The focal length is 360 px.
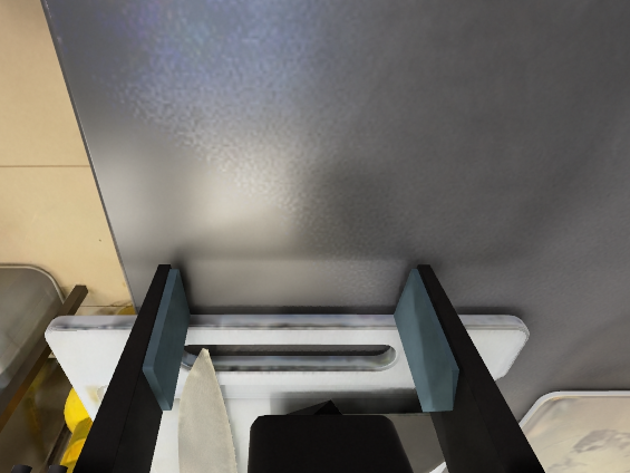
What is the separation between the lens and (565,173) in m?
0.12

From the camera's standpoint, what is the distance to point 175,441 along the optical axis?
0.19 m

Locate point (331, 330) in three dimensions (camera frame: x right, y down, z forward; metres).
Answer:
(0.006, 0.038, 0.146)

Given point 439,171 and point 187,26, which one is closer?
point 187,26

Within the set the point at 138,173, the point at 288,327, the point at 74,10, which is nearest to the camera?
the point at 74,10

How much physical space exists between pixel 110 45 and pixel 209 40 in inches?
1.00

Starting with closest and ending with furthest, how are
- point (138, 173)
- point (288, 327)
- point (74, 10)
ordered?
point (74, 10), point (138, 173), point (288, 327)

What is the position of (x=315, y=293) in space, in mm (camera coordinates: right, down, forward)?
(-1, 23, 144)

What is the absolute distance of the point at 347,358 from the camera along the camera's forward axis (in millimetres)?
168

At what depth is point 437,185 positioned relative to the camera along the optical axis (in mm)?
121

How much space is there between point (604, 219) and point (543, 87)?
0.193 feet

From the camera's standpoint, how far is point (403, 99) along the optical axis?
0.10 meters

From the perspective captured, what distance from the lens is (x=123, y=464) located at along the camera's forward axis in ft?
0.26

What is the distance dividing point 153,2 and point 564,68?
0.11 meters

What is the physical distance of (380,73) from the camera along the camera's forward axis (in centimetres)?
9.9

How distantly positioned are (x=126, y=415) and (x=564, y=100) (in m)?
0.14

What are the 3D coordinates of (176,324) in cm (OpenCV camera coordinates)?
(-4.8, 3.0, 11.9)

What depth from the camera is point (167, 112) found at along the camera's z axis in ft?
0.32

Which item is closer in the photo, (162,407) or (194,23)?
(194,23)

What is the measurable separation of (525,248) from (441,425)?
0.231ft

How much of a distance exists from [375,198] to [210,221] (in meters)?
0.06

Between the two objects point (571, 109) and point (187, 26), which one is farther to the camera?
point (571, 109)

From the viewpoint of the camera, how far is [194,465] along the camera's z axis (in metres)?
0.20
